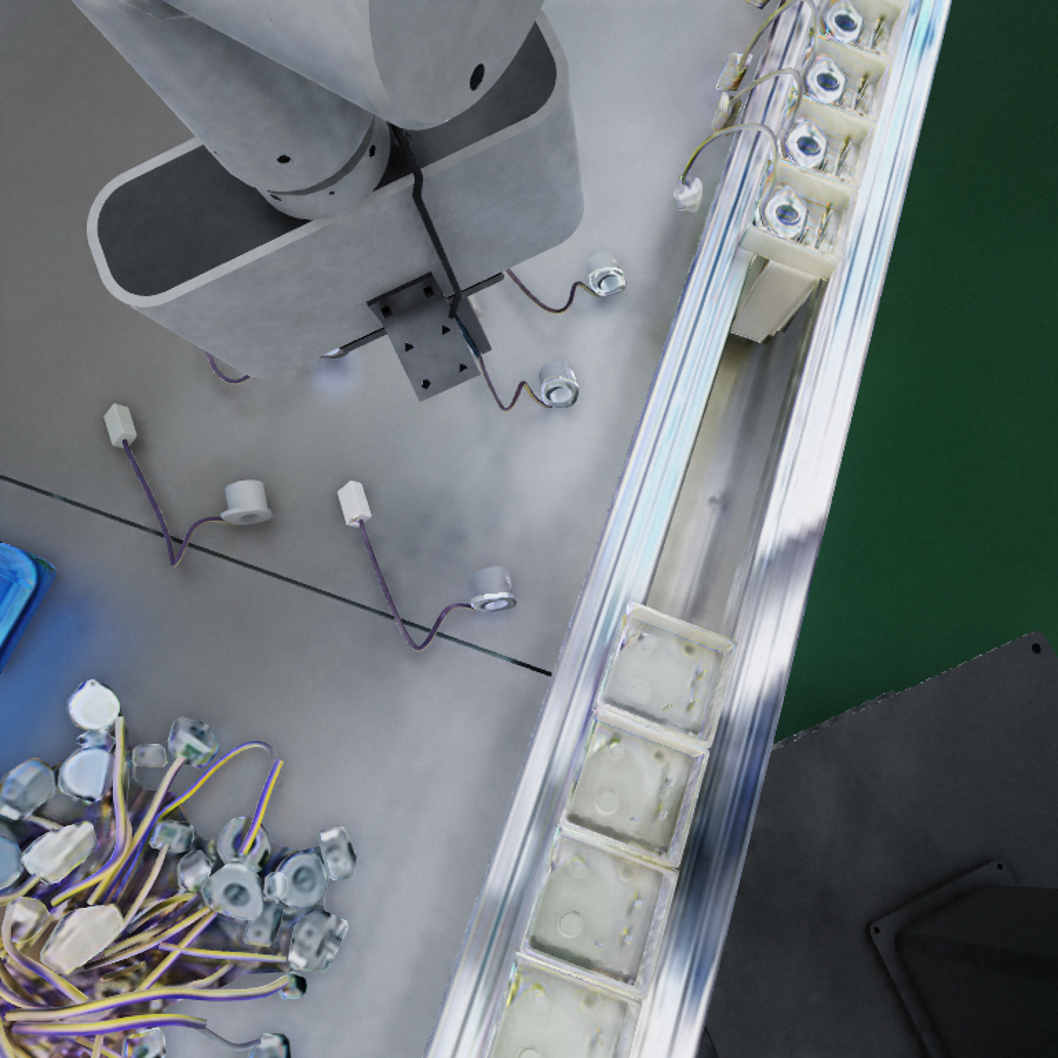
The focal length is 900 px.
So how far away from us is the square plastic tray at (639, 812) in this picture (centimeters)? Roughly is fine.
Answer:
39 cm
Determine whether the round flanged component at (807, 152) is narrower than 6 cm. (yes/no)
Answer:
yes
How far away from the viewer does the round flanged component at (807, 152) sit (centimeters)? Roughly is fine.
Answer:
51 cm
